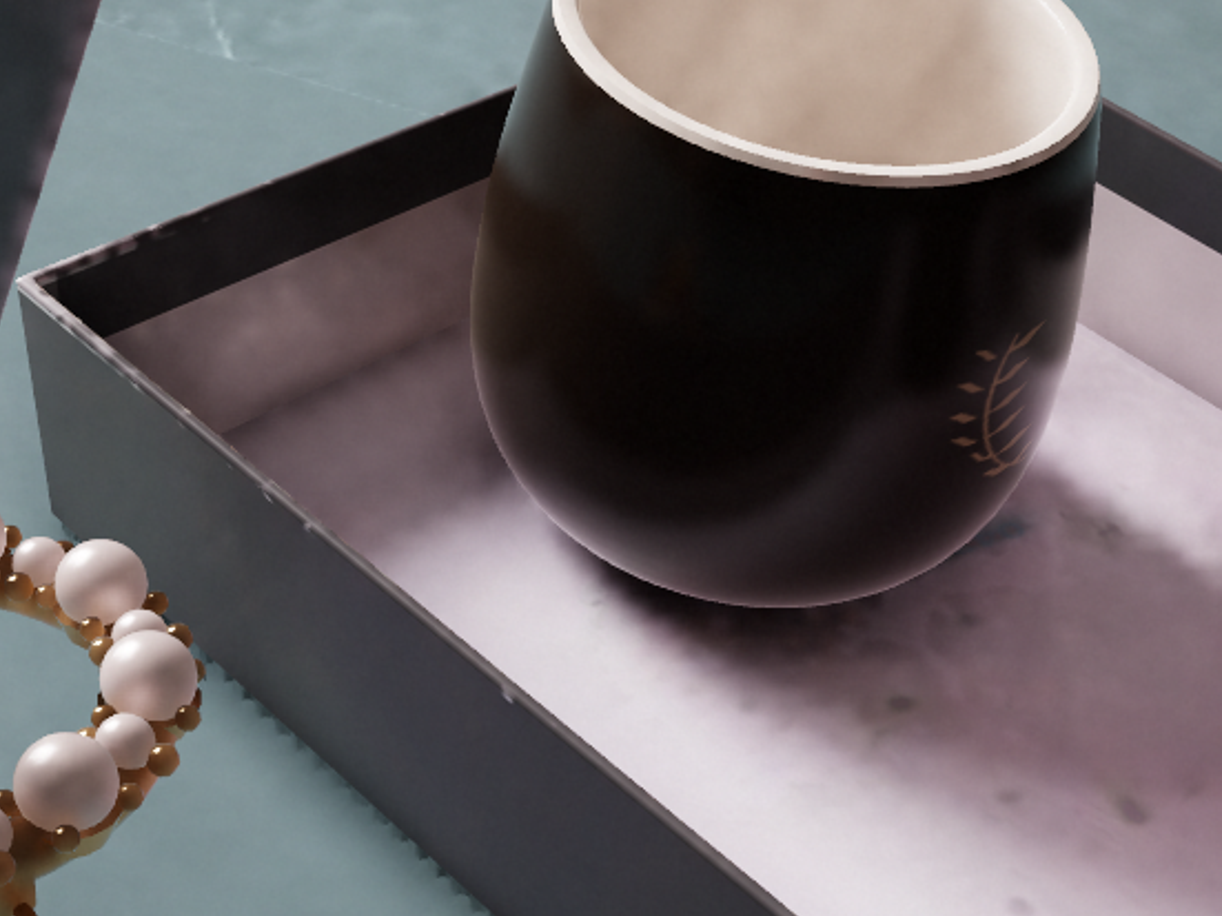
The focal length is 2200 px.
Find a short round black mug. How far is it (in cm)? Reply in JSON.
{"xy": [748, 154], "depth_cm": 25.8}
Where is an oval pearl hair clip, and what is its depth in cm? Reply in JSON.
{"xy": [76, 786], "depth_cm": 12.3}
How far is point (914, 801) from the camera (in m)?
0.29
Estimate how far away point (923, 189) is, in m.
0.26
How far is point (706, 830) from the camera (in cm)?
28.4
